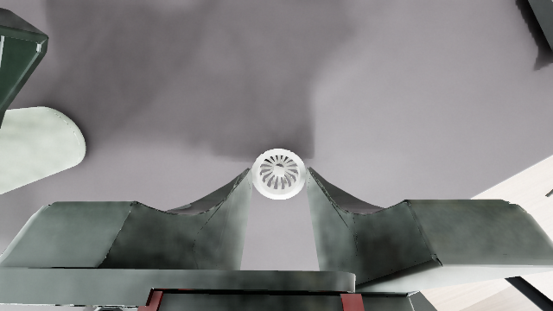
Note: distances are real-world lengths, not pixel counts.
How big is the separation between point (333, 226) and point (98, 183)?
0.820 ft

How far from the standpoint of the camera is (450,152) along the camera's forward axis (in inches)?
6.60

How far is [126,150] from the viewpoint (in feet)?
0.637

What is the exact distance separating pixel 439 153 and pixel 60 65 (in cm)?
33.4

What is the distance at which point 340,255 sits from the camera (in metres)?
0.074

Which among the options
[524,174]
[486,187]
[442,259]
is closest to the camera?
[442,259]

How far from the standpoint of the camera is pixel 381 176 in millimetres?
181

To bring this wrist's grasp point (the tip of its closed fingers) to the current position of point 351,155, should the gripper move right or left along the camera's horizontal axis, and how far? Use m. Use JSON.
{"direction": "right", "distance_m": 0.065}

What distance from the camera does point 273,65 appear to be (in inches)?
6.14

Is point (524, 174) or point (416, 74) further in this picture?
point (524, 174)

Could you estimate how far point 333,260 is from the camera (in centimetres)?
8.3

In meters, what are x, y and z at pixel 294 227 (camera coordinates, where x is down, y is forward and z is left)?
(0.076, 0.209, -0.019)

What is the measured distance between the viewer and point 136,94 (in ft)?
0.570

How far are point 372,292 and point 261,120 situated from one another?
5.43 inches

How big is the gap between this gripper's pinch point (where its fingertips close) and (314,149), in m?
0.047

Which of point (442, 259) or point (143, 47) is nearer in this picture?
point (442, 259)

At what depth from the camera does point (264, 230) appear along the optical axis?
0.701 ft

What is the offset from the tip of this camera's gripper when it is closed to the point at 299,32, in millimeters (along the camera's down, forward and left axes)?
(-99, 1, -16)

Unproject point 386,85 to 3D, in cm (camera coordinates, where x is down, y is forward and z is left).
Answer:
(-5.4, 15.4, -8.6)

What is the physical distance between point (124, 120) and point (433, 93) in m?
0.264

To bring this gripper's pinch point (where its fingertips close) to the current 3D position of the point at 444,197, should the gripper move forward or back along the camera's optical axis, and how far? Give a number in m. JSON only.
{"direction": "forward", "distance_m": 0.037}

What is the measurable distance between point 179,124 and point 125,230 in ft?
0.533

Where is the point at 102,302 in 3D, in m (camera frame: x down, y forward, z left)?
(0.020, 0.027, 0.024)

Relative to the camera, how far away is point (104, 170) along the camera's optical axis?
0.205 meters

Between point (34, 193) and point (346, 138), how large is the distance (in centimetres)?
34.3

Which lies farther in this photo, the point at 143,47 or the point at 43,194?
the point at 43,194

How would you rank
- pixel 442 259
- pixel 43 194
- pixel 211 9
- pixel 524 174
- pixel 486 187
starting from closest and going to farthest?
pixel 442 259 → pixel 211 9 → pixel 486 187 → pixel 43 194 → pixel 524 174
